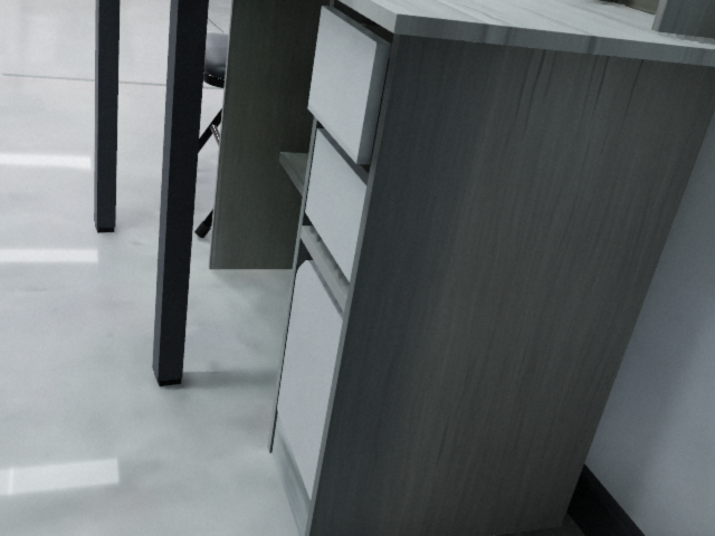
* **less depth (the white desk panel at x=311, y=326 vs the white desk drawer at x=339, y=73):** the white desk drawer
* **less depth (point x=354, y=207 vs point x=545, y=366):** point x=354, y=207
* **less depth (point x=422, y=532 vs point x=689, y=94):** point x=689, y=94
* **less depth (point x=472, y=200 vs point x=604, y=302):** point x=472, y=200
